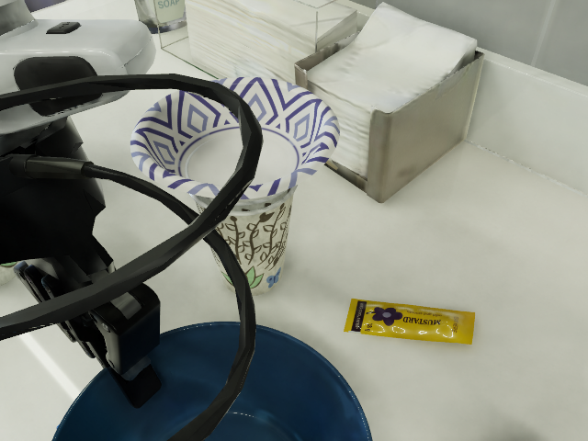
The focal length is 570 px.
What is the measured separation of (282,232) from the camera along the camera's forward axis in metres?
0.46

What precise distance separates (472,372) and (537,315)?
0.289 feet

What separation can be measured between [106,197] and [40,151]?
356mm

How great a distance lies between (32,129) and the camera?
26.0cm

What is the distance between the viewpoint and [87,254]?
281 mm

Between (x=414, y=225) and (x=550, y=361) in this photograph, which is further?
(x=414, y=225)

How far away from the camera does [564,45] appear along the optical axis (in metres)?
0.56

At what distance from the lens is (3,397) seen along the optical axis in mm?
437

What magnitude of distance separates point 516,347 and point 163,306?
300mm

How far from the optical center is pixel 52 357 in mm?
462

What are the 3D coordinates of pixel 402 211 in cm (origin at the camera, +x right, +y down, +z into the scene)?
(11.2, -0.9, 58.8)

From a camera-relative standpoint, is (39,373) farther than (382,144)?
No

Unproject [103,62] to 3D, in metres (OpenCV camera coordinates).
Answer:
(-0.076, -0.063, 0.228)

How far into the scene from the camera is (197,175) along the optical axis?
1.426ft

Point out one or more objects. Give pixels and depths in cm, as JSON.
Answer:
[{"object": "steel napkin holder", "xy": [395, 165], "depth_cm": 57.5}, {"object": "yellow packet", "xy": [370, 313], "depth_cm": 48.5}]

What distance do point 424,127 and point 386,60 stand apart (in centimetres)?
9.0

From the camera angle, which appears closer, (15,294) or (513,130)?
(15,294)

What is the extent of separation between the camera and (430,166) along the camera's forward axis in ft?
2.10
